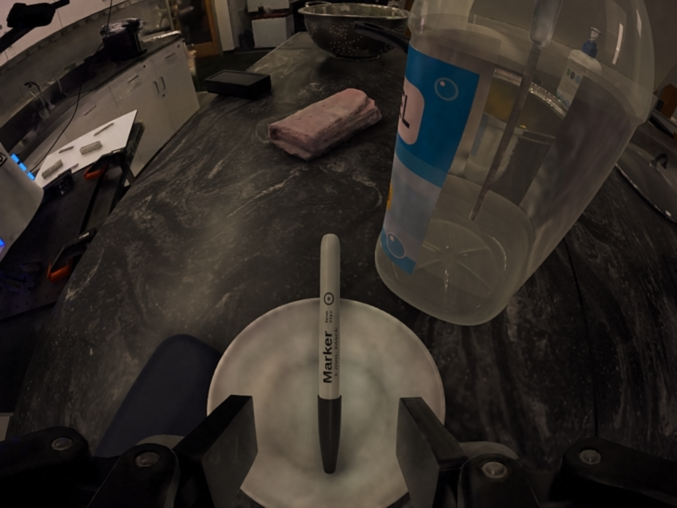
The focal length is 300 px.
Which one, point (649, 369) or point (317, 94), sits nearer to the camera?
point (649, 369)

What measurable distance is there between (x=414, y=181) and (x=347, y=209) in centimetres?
13.6

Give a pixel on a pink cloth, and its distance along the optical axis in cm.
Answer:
(313, 127), 30.1 cm

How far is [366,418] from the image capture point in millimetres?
163

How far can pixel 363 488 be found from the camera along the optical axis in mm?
120

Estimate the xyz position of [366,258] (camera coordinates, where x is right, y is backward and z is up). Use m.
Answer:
(0.022, -0.237, -0.003)

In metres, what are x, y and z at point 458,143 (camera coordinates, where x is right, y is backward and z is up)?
(0.048, -0.106, 0.044)

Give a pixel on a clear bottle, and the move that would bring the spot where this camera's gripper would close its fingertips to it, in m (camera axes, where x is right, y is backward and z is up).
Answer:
[560,93], offset (0.075, 0.014, 0.104)

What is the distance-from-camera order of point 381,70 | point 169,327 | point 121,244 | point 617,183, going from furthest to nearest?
point 381,70 → point 617,183 → point 121,244 → point 169,327

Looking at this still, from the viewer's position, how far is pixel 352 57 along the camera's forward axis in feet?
1.732

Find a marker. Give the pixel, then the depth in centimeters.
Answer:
[332,391], 14.1 centimeters

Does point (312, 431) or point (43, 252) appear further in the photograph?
point (43, 252)

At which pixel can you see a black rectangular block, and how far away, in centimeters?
[227,87], 42.0 centimeters

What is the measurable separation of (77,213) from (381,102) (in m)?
0.509

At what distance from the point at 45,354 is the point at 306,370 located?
0.843 ft

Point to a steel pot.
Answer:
(366,28)

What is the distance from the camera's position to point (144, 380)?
0.144m

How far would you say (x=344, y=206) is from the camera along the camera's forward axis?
27.2 cm

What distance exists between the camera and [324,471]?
140 mm

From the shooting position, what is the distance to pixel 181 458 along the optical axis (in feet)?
0.139

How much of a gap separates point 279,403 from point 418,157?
161 millimetres

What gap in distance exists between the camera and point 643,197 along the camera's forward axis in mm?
300
